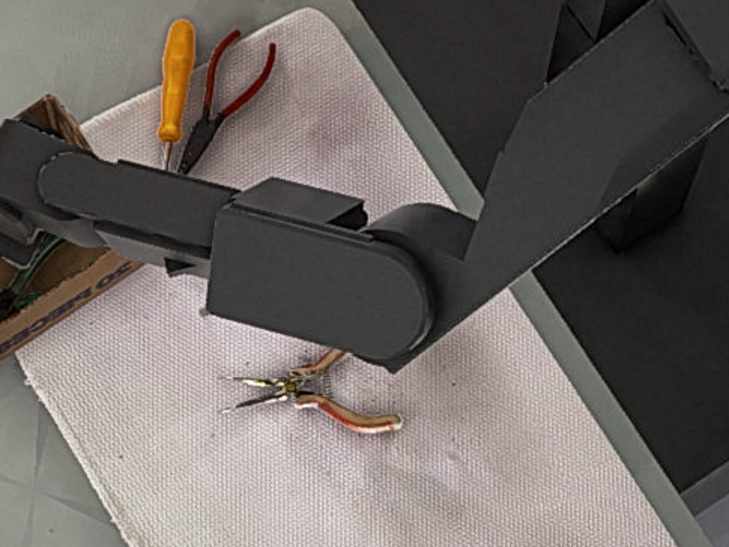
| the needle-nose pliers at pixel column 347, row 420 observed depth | 2.4 meters |
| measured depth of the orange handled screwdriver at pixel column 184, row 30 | 2.5 meters |
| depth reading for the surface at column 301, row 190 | 2.2 meters |
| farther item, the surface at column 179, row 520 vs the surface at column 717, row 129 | the surface at column 717, row 129 |
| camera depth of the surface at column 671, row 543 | 2.4 meters |
